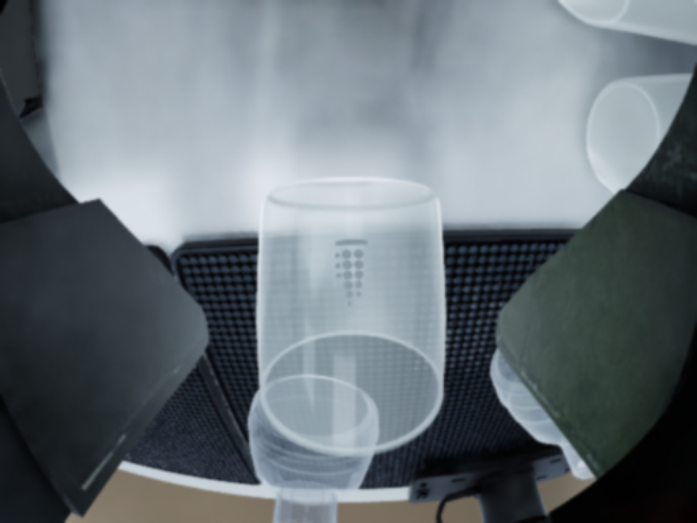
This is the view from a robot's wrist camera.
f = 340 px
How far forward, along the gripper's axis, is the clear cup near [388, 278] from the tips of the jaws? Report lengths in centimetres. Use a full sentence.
The gripper's remaining advance to be level with the clear cup near [388, 278] is 1.2 cm.

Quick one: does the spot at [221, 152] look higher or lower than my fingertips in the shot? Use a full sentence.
In the shot, the spot at [221, 152] appears higher than the fingertips.

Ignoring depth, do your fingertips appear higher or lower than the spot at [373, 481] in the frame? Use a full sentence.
The fingertips are higher in the frame.

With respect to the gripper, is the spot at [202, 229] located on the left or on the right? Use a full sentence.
The spot at [202, 229] lies to the gripper's left.

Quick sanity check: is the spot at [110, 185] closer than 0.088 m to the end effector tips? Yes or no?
No.

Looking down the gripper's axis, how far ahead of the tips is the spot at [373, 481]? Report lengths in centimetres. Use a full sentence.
The spot at [373, 481] lies ahead of the gripper tips, along the gripper axis, by 15.7 cm.

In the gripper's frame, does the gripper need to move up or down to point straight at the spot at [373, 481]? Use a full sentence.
In the gripper's frame, the vertical direction toward the spot at [373, 481] is down.

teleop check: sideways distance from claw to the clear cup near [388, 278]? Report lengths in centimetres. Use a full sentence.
The off-center distance of the clear cup near [388, 278] from the gripper centerline is 1.2 cm right.

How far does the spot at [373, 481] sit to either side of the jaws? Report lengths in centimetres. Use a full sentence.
Compared with the fingertips, the spot at [373, 481] sits off to the side by 2.7 cm right.

